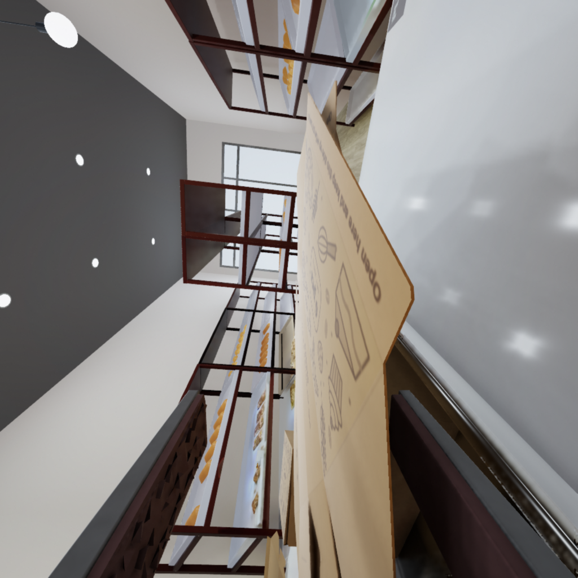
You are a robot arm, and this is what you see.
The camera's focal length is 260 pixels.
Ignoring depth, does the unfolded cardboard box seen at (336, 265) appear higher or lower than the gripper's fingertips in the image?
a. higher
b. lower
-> a
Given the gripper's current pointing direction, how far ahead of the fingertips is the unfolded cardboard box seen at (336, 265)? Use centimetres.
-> 1.0 cm
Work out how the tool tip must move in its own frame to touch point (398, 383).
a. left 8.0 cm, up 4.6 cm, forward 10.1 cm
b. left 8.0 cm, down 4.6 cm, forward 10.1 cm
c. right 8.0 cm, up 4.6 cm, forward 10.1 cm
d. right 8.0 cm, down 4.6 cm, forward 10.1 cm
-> d
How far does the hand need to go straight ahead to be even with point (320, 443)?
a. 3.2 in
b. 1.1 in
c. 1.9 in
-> c
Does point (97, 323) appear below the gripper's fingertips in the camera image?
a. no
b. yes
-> a
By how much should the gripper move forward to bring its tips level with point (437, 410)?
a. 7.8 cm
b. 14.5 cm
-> a
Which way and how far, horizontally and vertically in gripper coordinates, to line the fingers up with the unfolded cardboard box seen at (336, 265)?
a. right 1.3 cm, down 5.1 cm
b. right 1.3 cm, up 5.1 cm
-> b
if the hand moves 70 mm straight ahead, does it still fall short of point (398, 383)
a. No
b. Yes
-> b
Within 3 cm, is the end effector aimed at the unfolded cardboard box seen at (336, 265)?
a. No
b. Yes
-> a
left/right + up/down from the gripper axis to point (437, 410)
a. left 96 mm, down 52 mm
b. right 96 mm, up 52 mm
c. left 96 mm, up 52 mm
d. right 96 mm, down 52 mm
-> d
